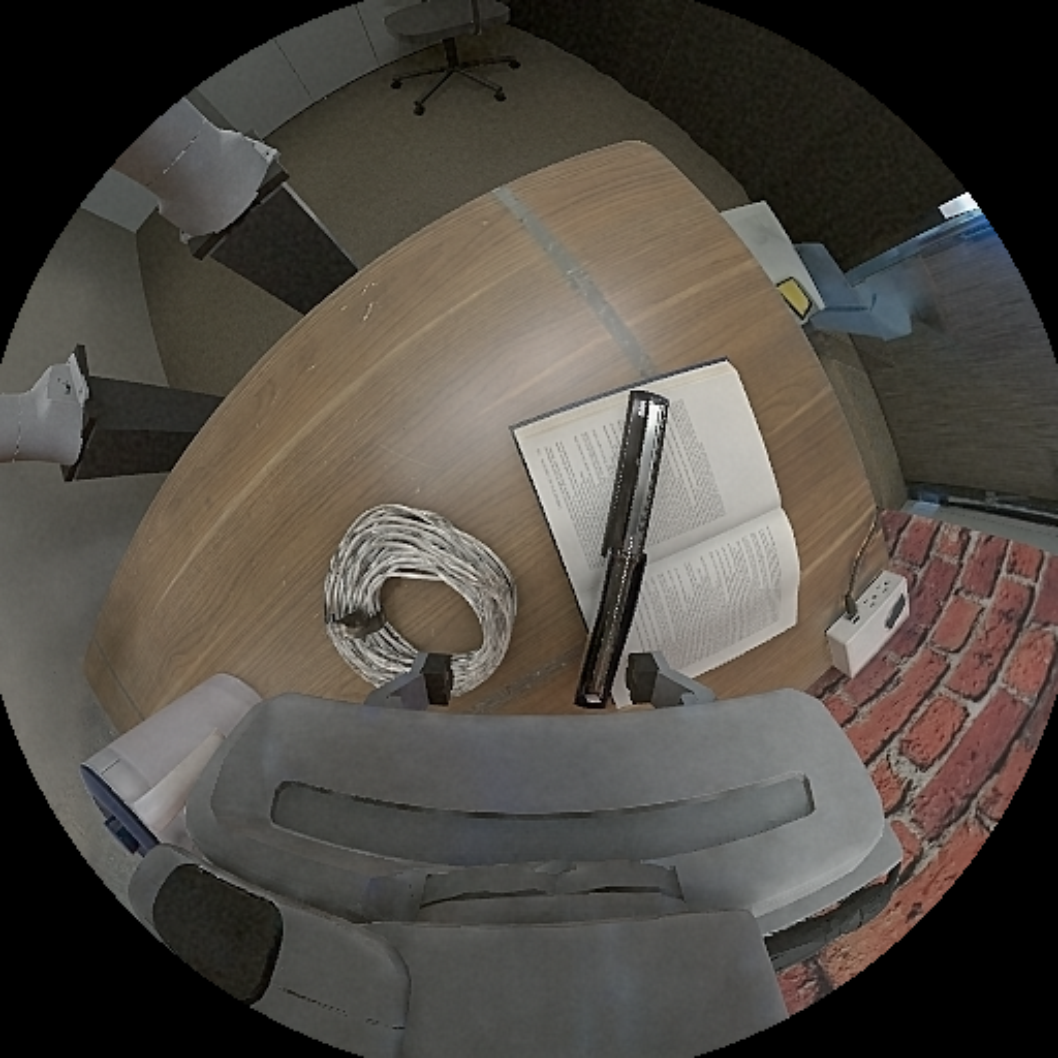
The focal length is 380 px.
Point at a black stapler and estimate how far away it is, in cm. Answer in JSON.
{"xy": [627, 556], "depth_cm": 30.9}
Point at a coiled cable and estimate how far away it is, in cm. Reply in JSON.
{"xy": [439, 556], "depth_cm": 31.4}
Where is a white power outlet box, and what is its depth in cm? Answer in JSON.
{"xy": [850, 645], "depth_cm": 33.8}
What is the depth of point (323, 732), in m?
0.092
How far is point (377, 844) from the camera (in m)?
0.062
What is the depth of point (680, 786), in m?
0.077
